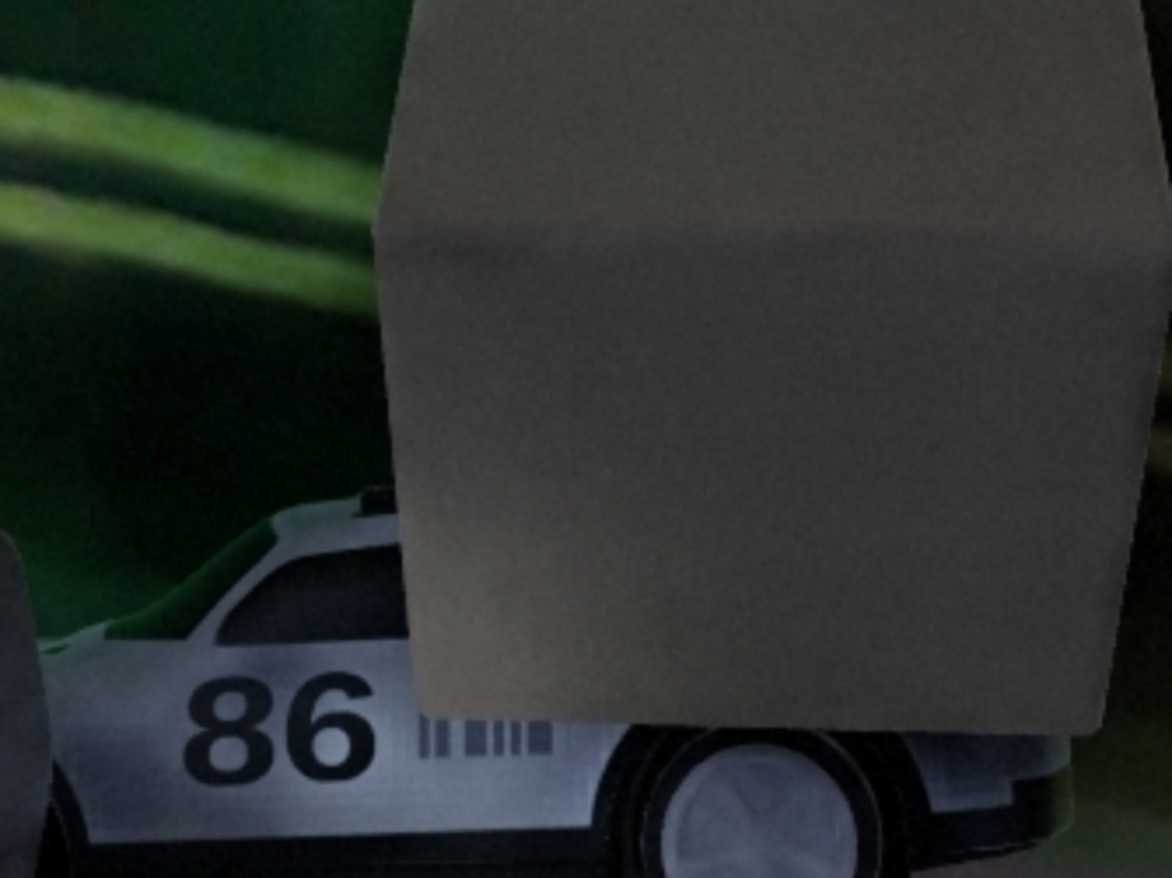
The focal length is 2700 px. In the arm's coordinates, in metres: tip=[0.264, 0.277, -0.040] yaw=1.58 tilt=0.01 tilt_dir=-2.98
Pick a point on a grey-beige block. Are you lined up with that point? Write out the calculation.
Grey-beige block: at (683, 85)
Going straight down, the gripper lands at: (783, 484)
Error right in the picture ≈ -0.004 m
Error up in the picture ≈ 0.013 m
Picture right, in the arm's axes = (cos(yaw), sin(yaw)) = (cos(1.58), sin(1.58)) = (-0.009, 1.000)
Picture up, in the arm's axes = (-sin(yaw), cos(yaw)) = (-1.000, -0.009)
Move = error right × picture right + error up × picture up = -0.004 × (-0.009, 1.000) + 0.013 × (-1.000, -0.009) = (-0.013, -0.004) m
Target = tip + move = (0.264, 0.277) + (-0.013, -0.004) = (0.251, 0.273) m
Length of the move = √((-0.013)² + (-0.004)²) = 0.014 m
Lined up (within 0.02 m)? 0.014 < 0.02, so yes
